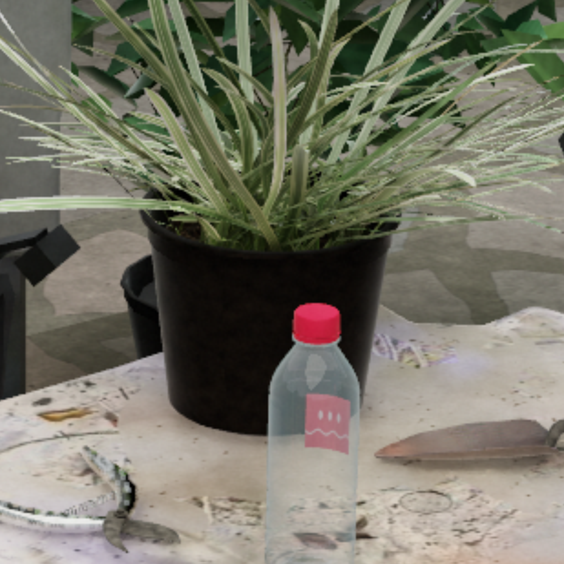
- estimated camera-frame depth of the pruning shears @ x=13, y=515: 2.57 m
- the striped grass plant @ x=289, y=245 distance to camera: 2.70 m
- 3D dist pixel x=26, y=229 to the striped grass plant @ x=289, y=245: 0.31 m
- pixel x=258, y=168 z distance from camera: 2.58 m
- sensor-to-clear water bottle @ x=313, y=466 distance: 2.45 m
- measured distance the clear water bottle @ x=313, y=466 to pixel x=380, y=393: 0.37 m
